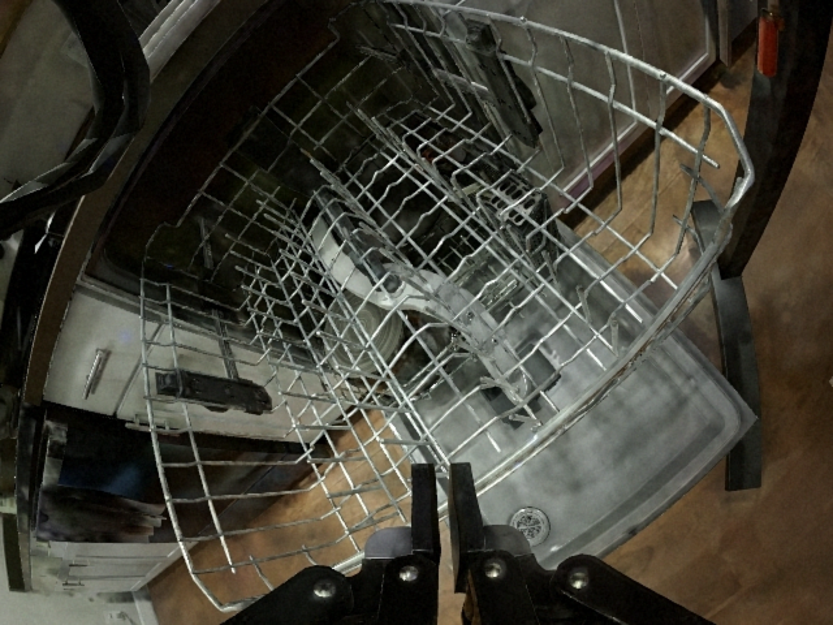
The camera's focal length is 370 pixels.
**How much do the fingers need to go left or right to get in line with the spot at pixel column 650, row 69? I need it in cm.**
It's 13.0 centimeters to the right.

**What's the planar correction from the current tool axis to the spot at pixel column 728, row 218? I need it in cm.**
Move 13.9 centimeters to the right and 9.2 centimeters up.

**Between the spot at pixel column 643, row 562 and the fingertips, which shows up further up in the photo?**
The fingertips are further up in the photo.

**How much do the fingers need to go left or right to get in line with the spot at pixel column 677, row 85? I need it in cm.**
It's 14.0 centimeters to the right.

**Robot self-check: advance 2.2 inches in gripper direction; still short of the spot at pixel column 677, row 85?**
Yes.

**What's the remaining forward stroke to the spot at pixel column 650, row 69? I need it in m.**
Roughly 0.100 meters ahead of the tips.

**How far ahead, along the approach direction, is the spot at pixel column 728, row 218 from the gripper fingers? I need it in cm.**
About 4.4 centimeters.

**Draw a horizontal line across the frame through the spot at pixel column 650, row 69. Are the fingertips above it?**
No.

